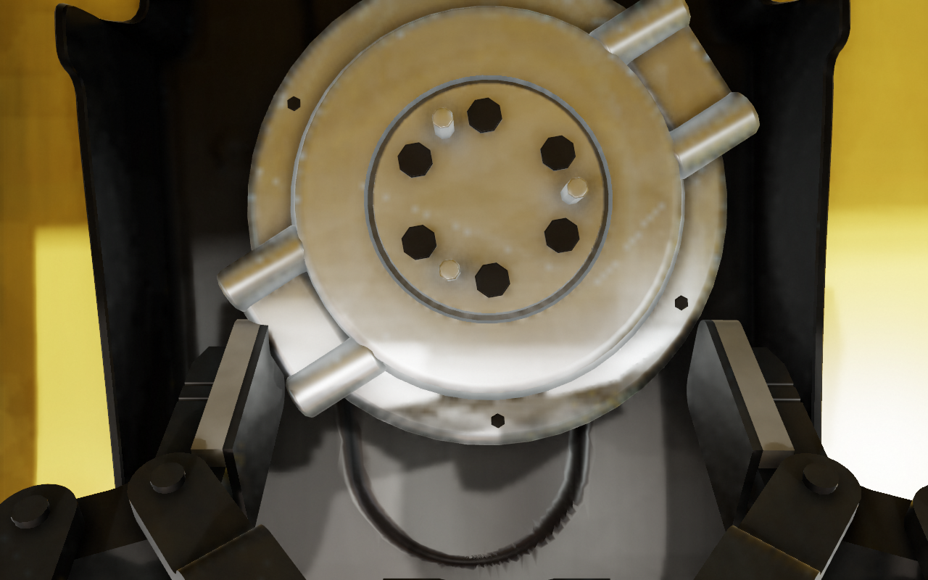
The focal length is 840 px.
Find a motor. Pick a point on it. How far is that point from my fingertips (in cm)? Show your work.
Where the fingertips would meet: pixel (485, 339), depth ≈ 17.4 cm
Motor: pixel (525, 242), depth ≈ 15.4 cm
Forward = object depth − fingertip depth = 15.4 − 17.4 = -2.0 cm
Right of the fingertips ≈ 0.7 cm
Down from the fingertips ≈ -1.9 cm
Distance = √(forward² + right² + down²) = √((-2.0)² + 0.7² + (-1.9)²) = 2.8 cm
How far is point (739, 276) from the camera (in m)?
0.199
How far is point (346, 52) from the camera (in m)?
0.163
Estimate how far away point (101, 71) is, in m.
0.166
